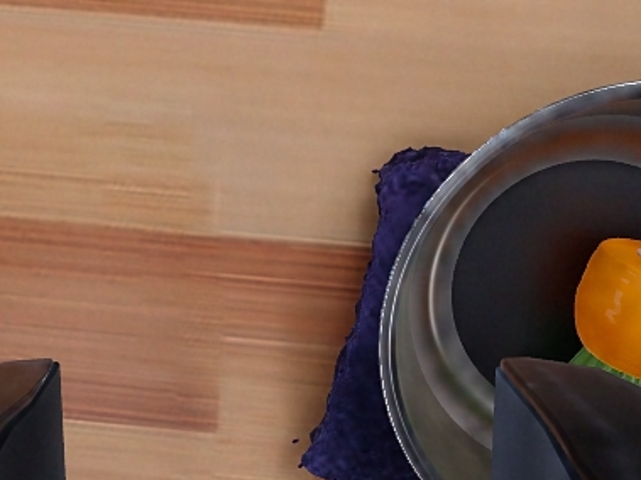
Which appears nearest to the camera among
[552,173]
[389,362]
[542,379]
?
[542,379]

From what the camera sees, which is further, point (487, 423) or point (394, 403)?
point (487, 423)

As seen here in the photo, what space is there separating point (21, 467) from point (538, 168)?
186mm

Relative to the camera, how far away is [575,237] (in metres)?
0.255

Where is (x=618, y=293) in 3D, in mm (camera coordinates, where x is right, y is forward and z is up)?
(69, 224, -12)

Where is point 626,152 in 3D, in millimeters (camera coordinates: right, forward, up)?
(79, 250, 22)

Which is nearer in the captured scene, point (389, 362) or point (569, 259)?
point (389, 362)

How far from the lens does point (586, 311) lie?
0.761 ft

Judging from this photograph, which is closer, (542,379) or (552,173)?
(542,379)

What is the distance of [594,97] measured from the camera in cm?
20.0

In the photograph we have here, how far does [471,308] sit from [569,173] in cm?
4.4

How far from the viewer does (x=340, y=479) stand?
0.257 m

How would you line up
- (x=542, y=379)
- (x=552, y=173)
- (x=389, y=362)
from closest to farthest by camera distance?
(x=542, y=379) → (x=389, y=362) → (x=552, y=173)

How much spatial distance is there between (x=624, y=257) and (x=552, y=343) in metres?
0.041

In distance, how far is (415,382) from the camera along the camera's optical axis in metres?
0.238

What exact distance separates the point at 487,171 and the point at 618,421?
0.162 meters

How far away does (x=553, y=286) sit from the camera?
0.257 metres

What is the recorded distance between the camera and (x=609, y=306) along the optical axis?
0.225 meters

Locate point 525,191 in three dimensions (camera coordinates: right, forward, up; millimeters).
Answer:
(54, 252, 13)

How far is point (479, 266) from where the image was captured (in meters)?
0.256

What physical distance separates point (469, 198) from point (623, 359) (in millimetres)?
57

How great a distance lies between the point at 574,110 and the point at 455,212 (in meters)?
0.057

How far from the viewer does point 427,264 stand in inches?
9.97
